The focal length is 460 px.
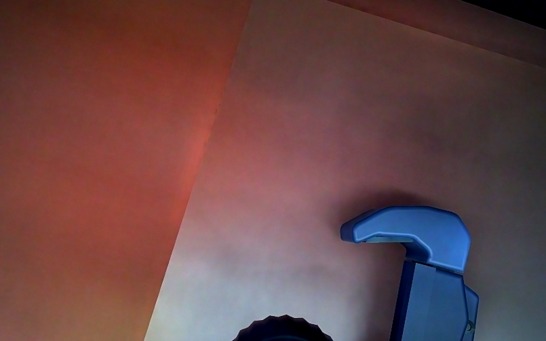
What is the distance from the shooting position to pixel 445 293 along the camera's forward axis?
0.148m

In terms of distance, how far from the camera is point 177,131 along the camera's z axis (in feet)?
0.571

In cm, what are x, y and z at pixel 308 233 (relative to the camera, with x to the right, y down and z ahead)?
(1.3, 2.3, 17.1)

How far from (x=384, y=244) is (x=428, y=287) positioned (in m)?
0.027

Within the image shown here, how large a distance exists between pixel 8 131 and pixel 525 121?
0.196 meters

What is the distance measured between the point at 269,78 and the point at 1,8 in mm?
108

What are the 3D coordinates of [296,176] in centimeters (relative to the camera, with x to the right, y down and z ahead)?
(0.8, 0.2, 17.3)

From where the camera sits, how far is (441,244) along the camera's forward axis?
15.0 cm

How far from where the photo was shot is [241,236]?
6.65 inches

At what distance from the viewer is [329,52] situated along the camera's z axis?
0.588 feet

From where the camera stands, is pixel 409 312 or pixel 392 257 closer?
pixel 409 312

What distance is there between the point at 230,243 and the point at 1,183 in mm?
90

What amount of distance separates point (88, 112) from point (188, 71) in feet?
0.136

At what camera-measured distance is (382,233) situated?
14.9 cm

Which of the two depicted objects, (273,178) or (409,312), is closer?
(409,312)

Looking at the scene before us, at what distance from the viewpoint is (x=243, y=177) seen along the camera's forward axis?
172 millimetres

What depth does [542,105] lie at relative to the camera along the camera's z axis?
181 millimetres

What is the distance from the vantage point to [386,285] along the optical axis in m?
0.170

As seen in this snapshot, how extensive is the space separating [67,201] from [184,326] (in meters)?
0.064

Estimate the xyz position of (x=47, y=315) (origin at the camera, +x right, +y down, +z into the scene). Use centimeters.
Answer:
(-8.3, 5.4, 16.3)

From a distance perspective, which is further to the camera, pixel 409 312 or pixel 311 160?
pixel 311 160
